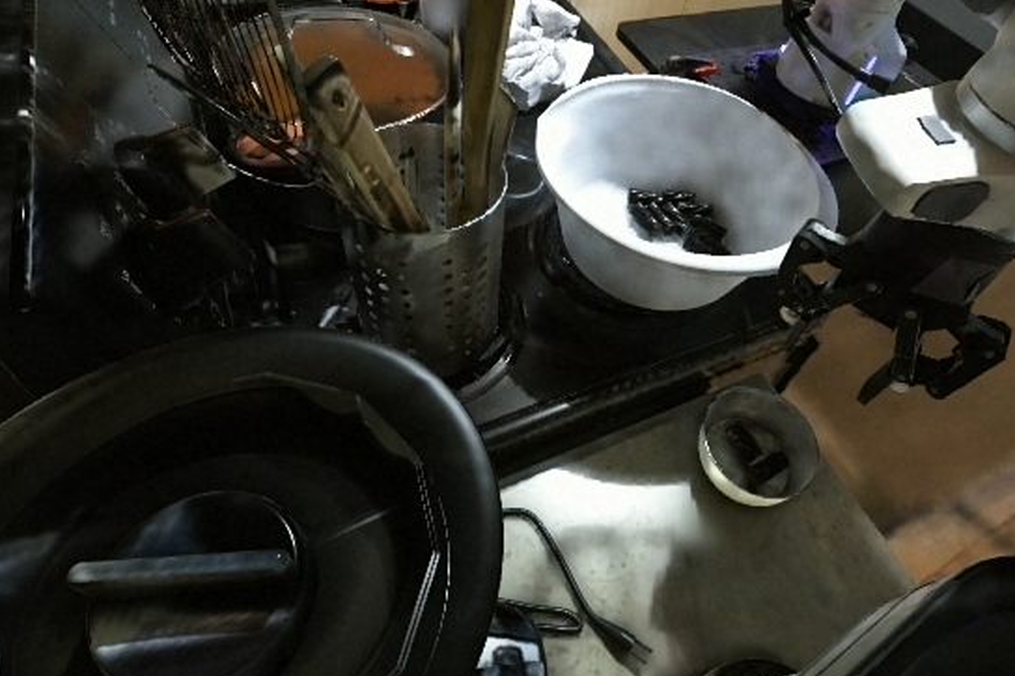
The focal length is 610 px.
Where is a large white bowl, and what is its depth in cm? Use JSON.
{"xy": [590, 142], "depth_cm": 66.0}
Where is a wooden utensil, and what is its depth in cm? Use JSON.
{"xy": [344, 122], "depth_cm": 32.2}
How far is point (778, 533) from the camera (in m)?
0.552
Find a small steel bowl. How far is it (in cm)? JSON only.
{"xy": [778, 434], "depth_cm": 61.2}
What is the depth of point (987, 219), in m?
0.285
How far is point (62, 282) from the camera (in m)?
0.241
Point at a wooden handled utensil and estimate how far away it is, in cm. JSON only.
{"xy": [484, 42], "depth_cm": 34.6}
